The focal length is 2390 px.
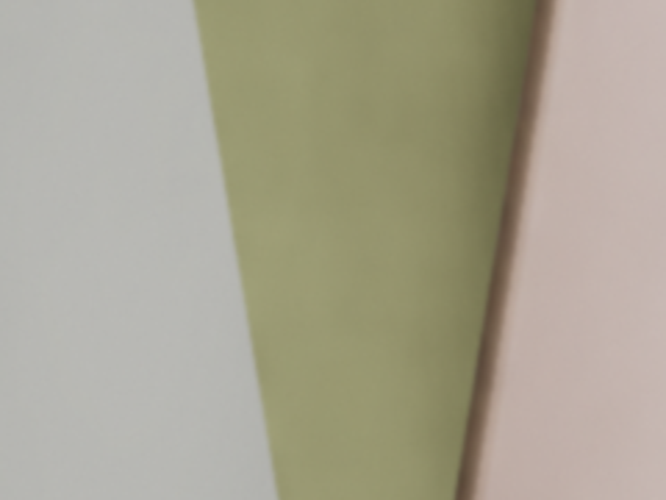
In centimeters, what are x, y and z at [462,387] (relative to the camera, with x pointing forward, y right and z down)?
(11.5, 0.6, 0.7)

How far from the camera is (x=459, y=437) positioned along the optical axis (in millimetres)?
117

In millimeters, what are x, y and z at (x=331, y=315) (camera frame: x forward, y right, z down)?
(115, 0, 3)

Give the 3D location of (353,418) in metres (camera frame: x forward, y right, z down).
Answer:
(0.119, 0.001, 0.008)

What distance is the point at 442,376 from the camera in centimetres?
11.5

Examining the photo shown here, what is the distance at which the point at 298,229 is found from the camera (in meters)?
0.112

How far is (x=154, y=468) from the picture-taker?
2037mm

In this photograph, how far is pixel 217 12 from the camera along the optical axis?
10.6 cm

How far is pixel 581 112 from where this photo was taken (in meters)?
0.085

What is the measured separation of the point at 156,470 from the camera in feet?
6.706

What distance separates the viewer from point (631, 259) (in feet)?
0.316

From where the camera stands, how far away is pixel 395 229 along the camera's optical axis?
0.110m
